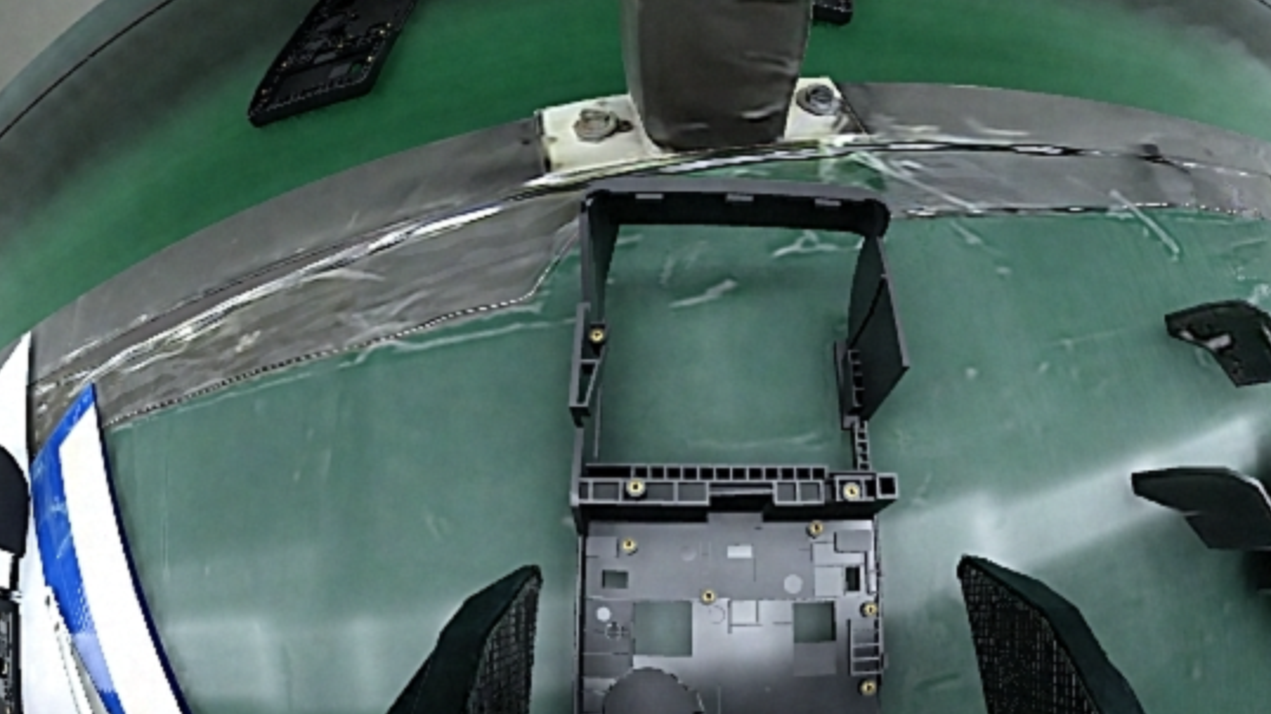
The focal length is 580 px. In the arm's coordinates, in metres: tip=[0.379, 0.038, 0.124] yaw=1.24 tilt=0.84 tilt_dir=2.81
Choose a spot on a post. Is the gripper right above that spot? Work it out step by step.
Post: pixel (712, 62)
Going straight down, the gripper lands at: (736, 584)
Gap right in the picture: about -0.004 m
Gap up in the picture: about 0.144 m
Picture right, in the arm's axes = (cos(yaw), sin(yaw)) = (cos(1.24), sin(1.24)) = (0.325, 0.946)
Picture up, in the arm's axes = (-sin(yaw), cos(yaw)) = (-0.946, 0.325)
Move = gap right * picture right + gap up * picture up = -0.004 * (0.325, 0.946) + 0.144 * (-0.946, 0.325) = (-0.138, 0.043) m
Goal = tip + move = (0.379, 0.038) + (-0.138, 0.043) = (0.241, 0.081) m
Distance to move = sqrt((-0.138)^2 + 0.043^2) = 0.145 m
Lined up (within 0.02 m)? 0.145 >= 0.02, so no
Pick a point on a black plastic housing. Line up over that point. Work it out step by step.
Black plastic housing: pixel (289, 88)
Going straight down, the gripper lands at: (736, 584)
Gap right in the picture: about -0.220 m
Gap up in the picture: about 0.232 m
Picture right, in the arm's axes = (cos(yaw), sin(yaw)) = (cos(1.24), sin(1.24)) = (0.325, 0.946)
Picture up, in the arm's axes = (-sin(yaw), cos(yaw)) = (-0.946, 0.325)
Move = gap right * picture right + gap up * picture up = -0.220 * (0.325, 0.946) + 0.232 * (-0.946, 0.325) = (-0.291, -0.133) m
Goal = tip + move = (0.379, 0.038) + (-0.291, -0.133) = (0.088, -0.095) m
Distance to move = sqrt((-0.291)^2 + (-0.133)^2) = 0.320 m
Lined up already (within 0.02 m)? 0.320 >= 0.02, so no
